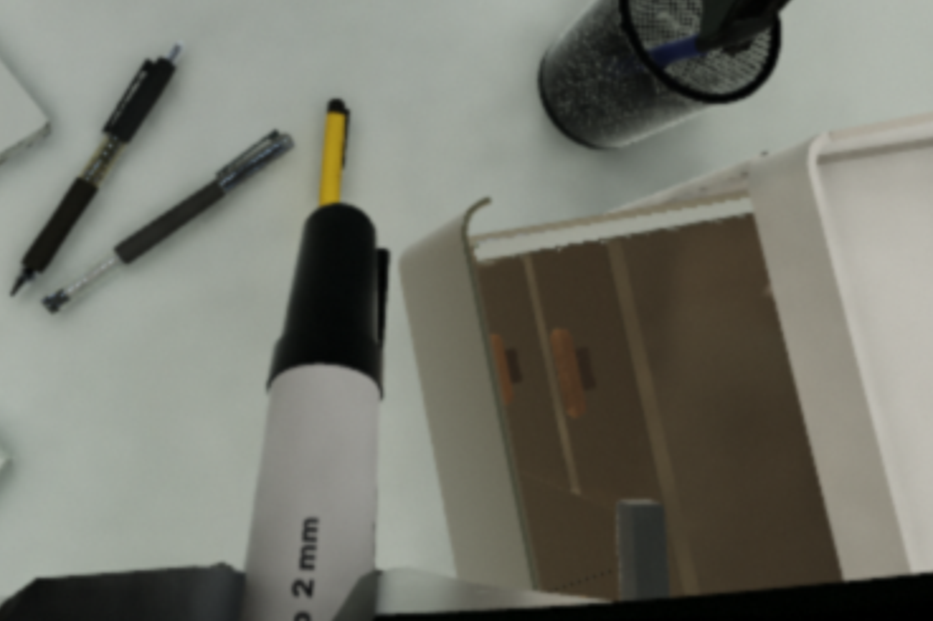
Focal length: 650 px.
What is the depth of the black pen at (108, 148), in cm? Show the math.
Actual size: about 14.8 cm
Edge pixels: (16, 296), (176, 40)
Size in pixels = sqrt((176 - 16)^2 + (296 - 40)^2) = 302 px
Depth = focal length * actual size / size in pixels = 650 * 14.8 / 302 = 31.9 cm
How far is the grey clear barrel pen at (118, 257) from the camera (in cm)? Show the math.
Actual size: about 9.9 cm
Edge pixels: (45, 306), (222, 188)
Size in pixels = sqrt((222 - 45)^2 + (306 - 188)^2) = 213 px
Depth = focal length * actual size / size in pixels = 650 * 9.9 / 213 = 30.2 cm
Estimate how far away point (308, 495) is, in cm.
7.5
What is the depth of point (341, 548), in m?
0.072
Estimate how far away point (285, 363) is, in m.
0.088
